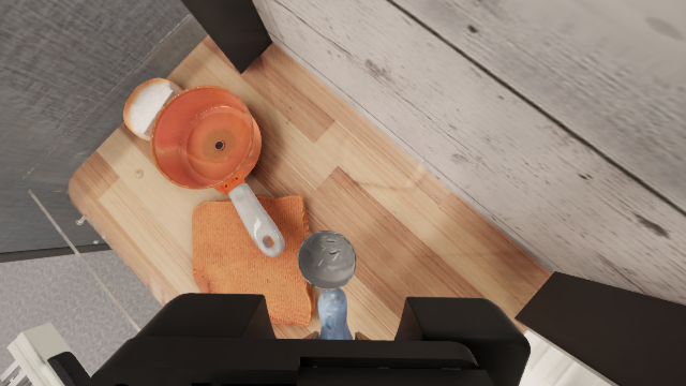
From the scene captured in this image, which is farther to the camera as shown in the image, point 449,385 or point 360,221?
point 360,221

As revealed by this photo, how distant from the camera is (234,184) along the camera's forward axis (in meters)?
0.183

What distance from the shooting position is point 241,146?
0.699 ft

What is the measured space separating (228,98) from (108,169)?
0.146 meters

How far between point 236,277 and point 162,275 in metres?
0.076

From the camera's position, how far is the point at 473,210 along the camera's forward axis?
19.4 cm

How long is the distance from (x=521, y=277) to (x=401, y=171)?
0.129 metres

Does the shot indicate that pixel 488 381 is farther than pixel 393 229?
No

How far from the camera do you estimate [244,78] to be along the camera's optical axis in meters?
0.226

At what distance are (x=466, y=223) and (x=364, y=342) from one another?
186 mm

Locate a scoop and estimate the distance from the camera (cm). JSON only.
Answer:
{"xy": [336, 266], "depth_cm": 15.1}

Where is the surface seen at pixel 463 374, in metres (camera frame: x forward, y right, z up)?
(0.035, 0.018, -0.028)

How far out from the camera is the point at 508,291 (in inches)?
7.26

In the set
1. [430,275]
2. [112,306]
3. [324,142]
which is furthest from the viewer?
[112,306]

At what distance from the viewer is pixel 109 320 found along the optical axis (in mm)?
823

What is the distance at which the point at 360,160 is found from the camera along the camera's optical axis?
20.7 centimetres

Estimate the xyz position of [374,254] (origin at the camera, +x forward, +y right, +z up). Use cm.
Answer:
(19.6, 2.7, -5.3)

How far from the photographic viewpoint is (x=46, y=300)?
0.852 metres
